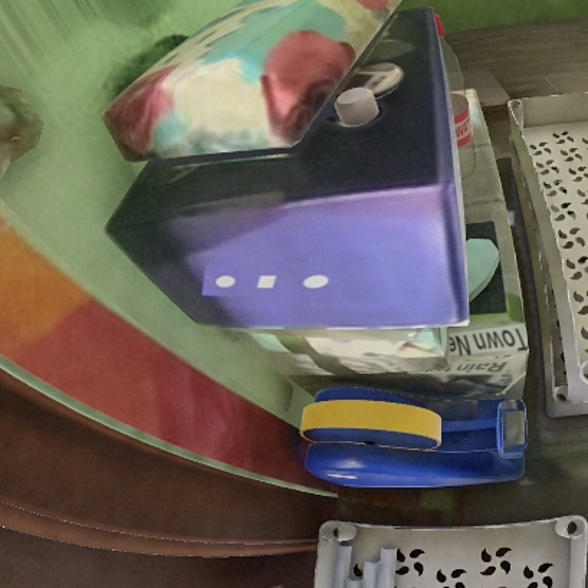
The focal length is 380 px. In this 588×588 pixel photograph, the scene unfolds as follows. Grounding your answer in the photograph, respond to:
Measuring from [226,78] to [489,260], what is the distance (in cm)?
21.2

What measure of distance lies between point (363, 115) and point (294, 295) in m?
0.073

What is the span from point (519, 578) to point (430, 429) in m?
0.167

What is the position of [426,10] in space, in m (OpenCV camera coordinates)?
(0.073, -0.161, 0.166)

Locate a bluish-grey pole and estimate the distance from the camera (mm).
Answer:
(340, 578), 263 mm

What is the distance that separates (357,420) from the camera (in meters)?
0.221

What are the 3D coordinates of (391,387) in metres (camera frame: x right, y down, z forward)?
(0.075, 0.075, 0.291)

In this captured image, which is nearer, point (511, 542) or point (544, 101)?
point (511, 542)

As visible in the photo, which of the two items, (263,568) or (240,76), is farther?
(263,568)

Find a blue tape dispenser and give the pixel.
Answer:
(465, 457)

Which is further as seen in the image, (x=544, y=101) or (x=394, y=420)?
(x=544, y=101)

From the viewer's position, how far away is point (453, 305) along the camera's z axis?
131mm

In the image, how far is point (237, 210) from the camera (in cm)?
11.6

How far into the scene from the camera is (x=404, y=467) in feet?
0.797

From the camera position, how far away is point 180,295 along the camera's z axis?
0.179 m

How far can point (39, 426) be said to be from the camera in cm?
12.4

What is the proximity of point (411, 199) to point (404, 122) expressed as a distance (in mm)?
33

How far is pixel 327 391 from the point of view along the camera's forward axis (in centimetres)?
28.2

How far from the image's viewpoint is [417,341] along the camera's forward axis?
160mm
